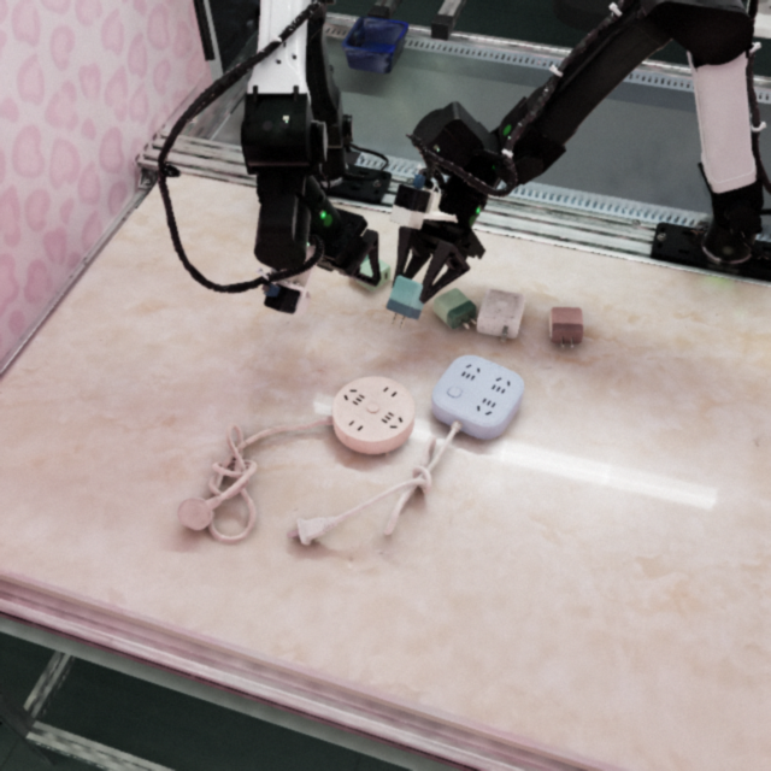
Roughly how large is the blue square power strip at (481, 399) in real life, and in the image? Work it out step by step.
Physical span ≈ 10.3 cm
Edge pixels: (443, 373), (511, 419)
Span in the image = sqrt((511 - 443)^2 + (419 - 373)^2) = 82 px
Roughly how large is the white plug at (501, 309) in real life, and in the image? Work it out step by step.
Physical span ≈ 6.2 cm
Edge pixels: (495, 335), (506, 291)
Span in the image = sqrt((506 - 495)^2 + (335 - 291)^2) = 45 px
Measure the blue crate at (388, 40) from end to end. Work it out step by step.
Physical span ≈ 10.9 cm
Edge pixels: (344, 39), (403, 49)
Span in the image = sqrt((403 - 344)^2 + (49 - 39)^2) = 60 px
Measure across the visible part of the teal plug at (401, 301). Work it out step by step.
Physical span ≈ 4.5 cm
Edge pixels: (389, 297), (422, 309)
Span in the image = sqrt((422 - 389)^2 + (309 - 297)^2) = 35 px
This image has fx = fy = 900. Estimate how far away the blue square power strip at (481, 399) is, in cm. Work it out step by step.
Depth = focal length * physical span / span in the image = 900 * 10.3 / 82 = 113.0 cm
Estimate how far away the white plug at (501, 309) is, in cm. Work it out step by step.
Depth = focal length * physical span / span in the image = 900 * 6.2 / 45 = 124.0 cm
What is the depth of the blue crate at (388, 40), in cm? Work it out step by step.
Depth = focal length * physical span / span in the image = 900 * 10.9 / 60 = 163.5 cm
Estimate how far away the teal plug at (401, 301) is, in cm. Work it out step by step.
Depth = focal length * physical span / span in the image = 900 * 4.5 / 35 = 115.7 cm
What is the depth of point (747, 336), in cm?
119.1
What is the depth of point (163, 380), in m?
1.17
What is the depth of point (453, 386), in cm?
110.8
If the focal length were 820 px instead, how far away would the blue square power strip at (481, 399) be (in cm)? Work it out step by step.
Depth = focal length * physical span / span in the image = 820 * 10.3 / 82 = 103.0 cm
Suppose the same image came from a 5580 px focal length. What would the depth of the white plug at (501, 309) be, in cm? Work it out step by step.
Depth = focal length * physical span / span in the image = 5580 * 6.2 / 45 = 768.8 cm
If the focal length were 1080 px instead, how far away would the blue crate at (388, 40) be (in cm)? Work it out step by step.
Depth = focal length * physical span / span in the image = 1080 * 10.9 / 60 = 196.2 cm
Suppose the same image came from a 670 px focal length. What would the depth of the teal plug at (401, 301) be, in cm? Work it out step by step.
Depth = focal length * physical span / span in the image = 670 * 4.5 / 35 = 86.1 cm
